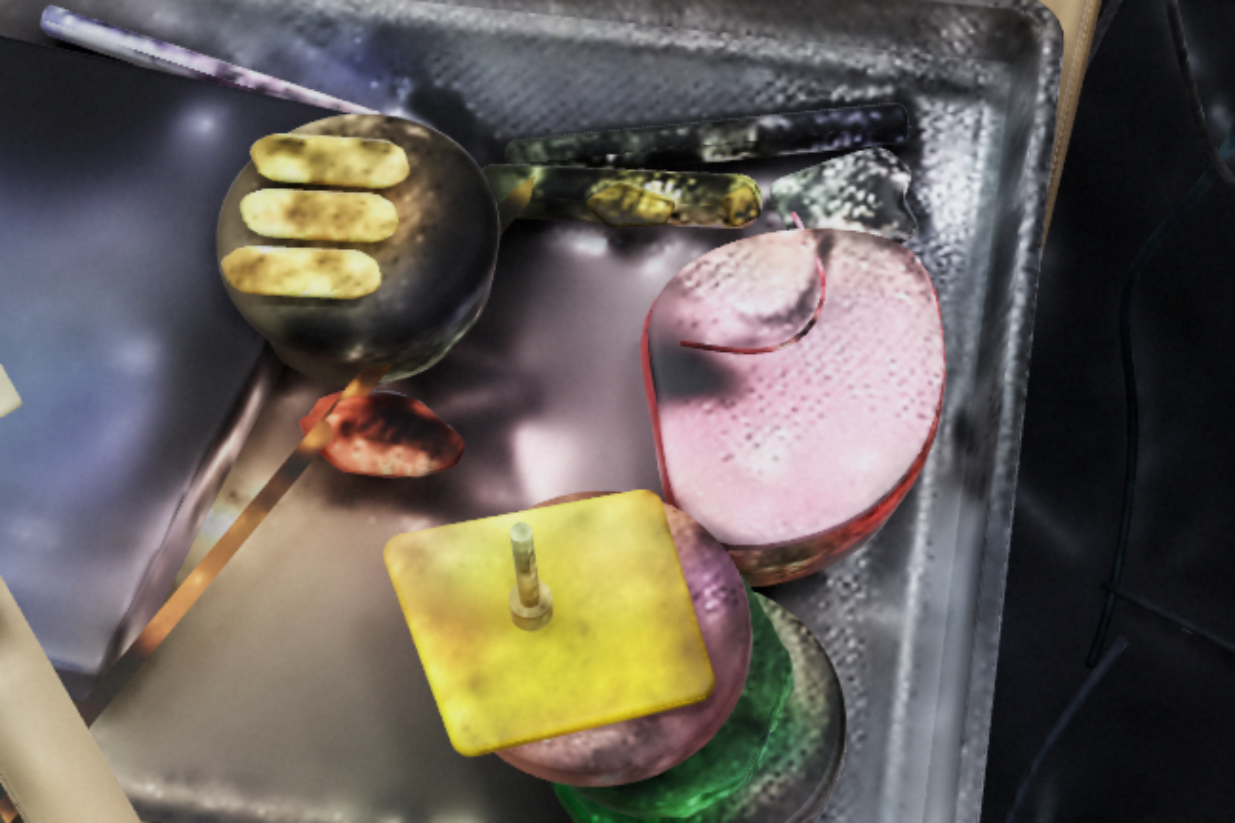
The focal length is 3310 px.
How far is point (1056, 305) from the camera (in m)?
1.813
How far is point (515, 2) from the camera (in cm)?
108.6
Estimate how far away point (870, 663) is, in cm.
96.5
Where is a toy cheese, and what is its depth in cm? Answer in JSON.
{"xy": [448, 601], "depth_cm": 92.5}
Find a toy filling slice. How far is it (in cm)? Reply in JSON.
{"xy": [648, 757], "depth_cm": 90.3}
